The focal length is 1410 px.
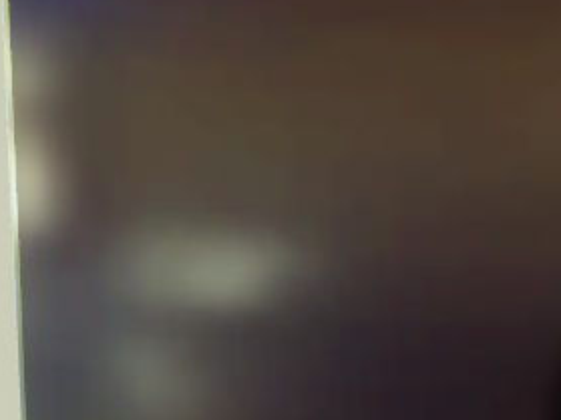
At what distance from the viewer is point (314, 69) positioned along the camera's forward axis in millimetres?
119

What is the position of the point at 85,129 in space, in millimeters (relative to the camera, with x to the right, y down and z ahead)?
(-18, -7, 132)

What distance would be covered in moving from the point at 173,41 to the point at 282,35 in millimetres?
11

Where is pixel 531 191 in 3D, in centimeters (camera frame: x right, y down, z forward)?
(2.0, -0.1, 11.0)

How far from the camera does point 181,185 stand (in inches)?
4.99

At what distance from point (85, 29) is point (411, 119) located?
0.034 metres

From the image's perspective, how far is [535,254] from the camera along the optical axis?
11.1cm

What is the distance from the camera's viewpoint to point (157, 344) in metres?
0.130

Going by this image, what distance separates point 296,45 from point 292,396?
30 millimetres

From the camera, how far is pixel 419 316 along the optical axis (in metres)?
0.116

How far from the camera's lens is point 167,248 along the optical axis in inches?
5.04

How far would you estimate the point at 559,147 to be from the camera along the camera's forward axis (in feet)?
0.357

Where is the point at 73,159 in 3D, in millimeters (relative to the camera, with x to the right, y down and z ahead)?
(-19, -5, 133)

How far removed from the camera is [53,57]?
0.133m

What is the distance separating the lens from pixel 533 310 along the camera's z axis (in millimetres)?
111

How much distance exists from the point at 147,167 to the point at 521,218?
3.6cm

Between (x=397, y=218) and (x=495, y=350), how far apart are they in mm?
14
